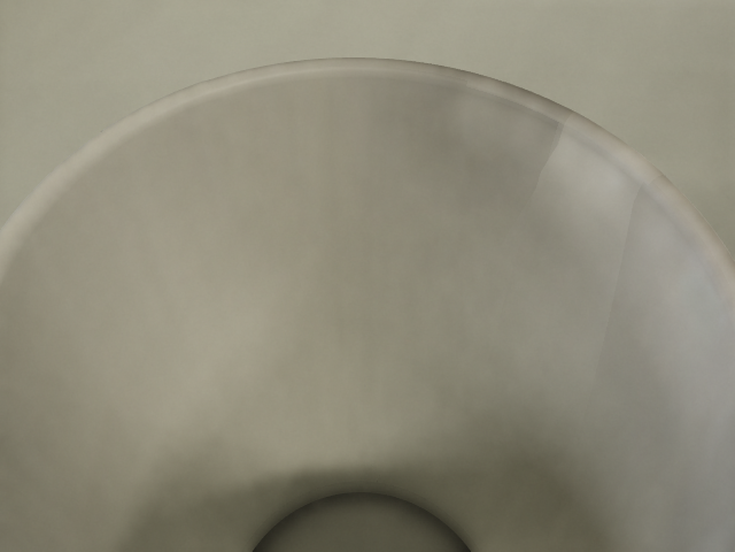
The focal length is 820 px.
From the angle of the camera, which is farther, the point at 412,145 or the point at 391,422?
the point at 391,422

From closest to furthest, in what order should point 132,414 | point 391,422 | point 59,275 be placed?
point 59,275
point 132,414
point 391,422

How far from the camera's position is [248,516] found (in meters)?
0.17

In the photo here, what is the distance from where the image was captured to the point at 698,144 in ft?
0.90

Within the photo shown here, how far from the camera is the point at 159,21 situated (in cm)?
31.6

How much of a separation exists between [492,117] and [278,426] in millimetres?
81

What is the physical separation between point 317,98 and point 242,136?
0.039ft

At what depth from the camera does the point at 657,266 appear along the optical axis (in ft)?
0.33

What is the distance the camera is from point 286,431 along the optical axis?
0.545 ft

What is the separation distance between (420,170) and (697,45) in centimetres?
23.1

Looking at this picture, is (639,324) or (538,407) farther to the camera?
(538,407)

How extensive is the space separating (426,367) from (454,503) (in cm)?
4.1

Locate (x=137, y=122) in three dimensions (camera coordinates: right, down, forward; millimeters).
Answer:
(-29, -20, 105)

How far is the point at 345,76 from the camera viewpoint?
113 millimetres

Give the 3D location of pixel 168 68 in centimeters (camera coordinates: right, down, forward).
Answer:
(-7.2, -7.5, 29.8)

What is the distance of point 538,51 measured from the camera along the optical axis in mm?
306

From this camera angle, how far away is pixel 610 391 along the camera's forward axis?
11.5 cm

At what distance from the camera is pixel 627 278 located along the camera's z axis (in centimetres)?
10.6

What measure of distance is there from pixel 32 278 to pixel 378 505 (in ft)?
0.37

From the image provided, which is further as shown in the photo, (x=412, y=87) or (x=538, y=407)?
(x=538, y=407)

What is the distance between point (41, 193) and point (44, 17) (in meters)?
0.25

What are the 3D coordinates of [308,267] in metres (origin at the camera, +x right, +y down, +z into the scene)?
(-0.010, -0.001, 0.137)

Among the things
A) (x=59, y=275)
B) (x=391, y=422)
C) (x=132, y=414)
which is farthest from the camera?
(x=391, y=422)
